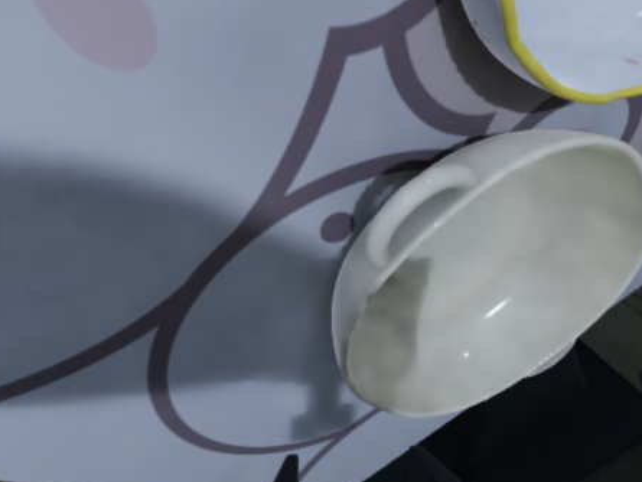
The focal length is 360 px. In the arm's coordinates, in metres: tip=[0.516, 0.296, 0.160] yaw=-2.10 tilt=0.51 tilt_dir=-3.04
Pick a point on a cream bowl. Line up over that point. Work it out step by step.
Cream bowl: pixel (443, 302)
Where the gripper would land: (271, 259)
Error right in the image ≈ 0.112 m
Error up in the image ≈ -0.063 m
Image right, in the arm's axes = (cos(yaw), sin(yaw)) = (cos(-2.10), sin(-2.10)) = (-0.505, -0.863)
Image up, in the arm's axes = (-sin(yaw), cos(yaw)) = (0.863, -0.505)
Move = error right × image right + error up × image up = 0.112 × (-0.505, -0.863) + (-0.063) × (0.863, -0.505) = (-0.111, -0.065) m
New position = tip + move = (0.516, 0.296) + (-0.111, -0.065) = (0.405, 0.231) m
Length of the move = √((-0.111)² + (-0.065)²) = 0.129 m
Lined up before the move (within 0.02 m)? 0.129 ≥ 0.02, so no
